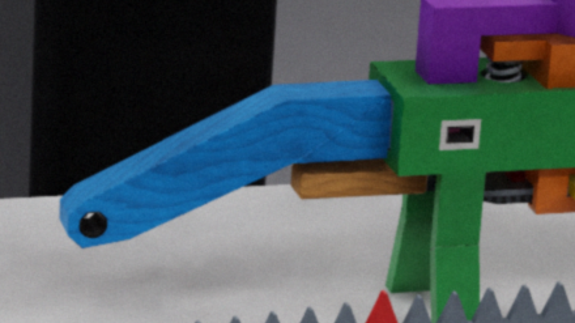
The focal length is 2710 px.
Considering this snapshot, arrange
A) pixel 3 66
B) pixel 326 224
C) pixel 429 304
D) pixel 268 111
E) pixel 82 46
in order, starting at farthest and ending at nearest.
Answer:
pixel 3 66
pixel 82 46
pixel 326 224
pixel 429 304
pixel 268 111

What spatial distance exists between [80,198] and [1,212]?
0.488ft

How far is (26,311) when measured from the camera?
1.067m

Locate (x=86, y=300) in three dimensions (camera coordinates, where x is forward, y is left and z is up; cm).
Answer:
(108.2, 8.0, -5.5)

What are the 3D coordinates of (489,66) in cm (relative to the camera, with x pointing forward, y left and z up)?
(105.3, -7.8, 3.7)

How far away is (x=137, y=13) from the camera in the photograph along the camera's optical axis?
1.622 meters

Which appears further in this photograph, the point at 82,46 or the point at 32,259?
the point at 82,46

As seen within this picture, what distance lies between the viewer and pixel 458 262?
1.052 m

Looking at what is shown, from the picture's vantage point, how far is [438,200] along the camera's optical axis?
104.4 centimetres

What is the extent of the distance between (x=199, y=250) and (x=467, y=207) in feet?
0.460

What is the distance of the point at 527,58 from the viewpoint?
3.423 feet

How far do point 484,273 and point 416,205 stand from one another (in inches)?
2.56

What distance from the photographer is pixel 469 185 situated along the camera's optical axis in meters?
1.044

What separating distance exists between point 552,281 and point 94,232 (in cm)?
21.1

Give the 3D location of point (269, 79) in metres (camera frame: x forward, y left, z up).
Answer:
(1.665, 0.011, 0.051)

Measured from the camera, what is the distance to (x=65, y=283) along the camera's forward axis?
1.096m

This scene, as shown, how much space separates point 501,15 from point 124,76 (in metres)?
0.626

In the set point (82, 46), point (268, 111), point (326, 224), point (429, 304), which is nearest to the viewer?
point (268, 111)

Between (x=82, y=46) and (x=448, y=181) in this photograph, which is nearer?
(x=448, y=181)

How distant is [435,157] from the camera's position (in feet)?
3.396

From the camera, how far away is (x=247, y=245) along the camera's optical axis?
3.755 ft

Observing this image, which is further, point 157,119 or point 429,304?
point 157,119

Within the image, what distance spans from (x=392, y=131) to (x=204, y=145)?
73 mm
